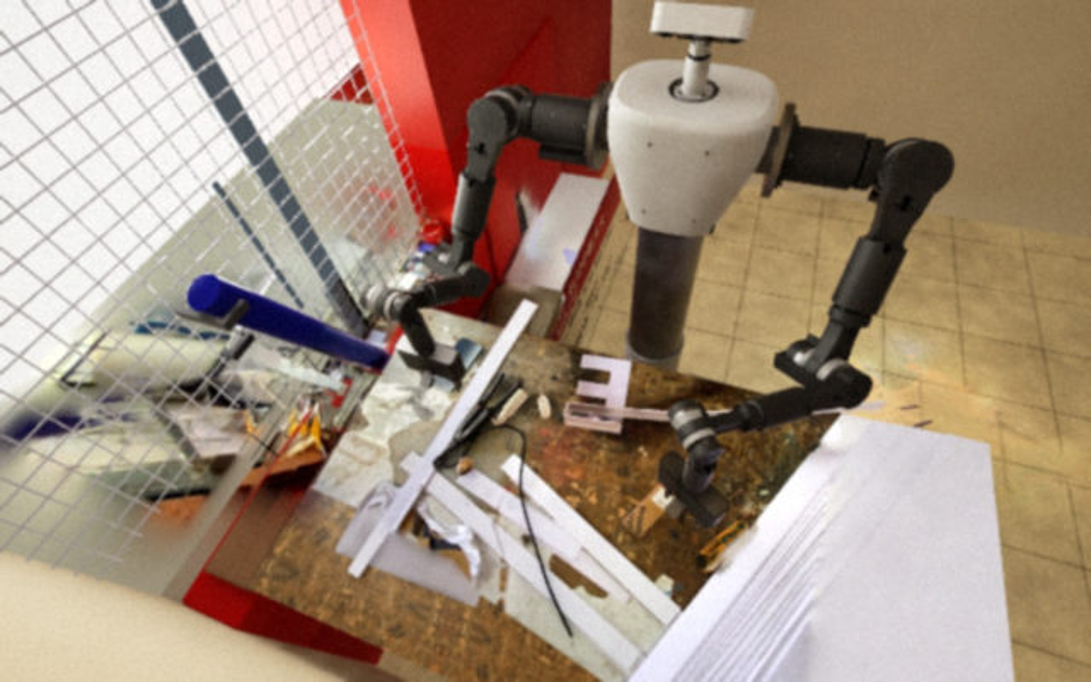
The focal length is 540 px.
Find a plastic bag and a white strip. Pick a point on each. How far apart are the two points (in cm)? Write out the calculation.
Plastic bag: pixel (421, 560), depth ~ 115.6 cm
White strip: pixel (481, 520), depth ~ 120.6 cm
Difference across the image ~ 14.0 cm
Depth difference = 120.6 - 115.6 = 5.0 cm
Total distance = sqrt(difference across the image**2 + depth difference**2) = sqrt(14.0**2 + 5.0**2) = 14.9 cm
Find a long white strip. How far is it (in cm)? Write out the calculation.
Location: (604, 551)
Edge pixels: (523, 474), (673, 617)
Size in pixels = sqrt((673 - 523)**2 + (617 - 474)**2) = 207 px
True size ~ 43.1 cm
Depth = focal length * true size / size in pixels = 540 * 43.1 / 207 = 112.4 cm
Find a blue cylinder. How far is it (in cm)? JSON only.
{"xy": [200, 295], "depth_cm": 96.9}
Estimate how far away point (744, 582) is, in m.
1.092
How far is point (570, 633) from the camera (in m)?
1.060
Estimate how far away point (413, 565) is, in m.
1.154
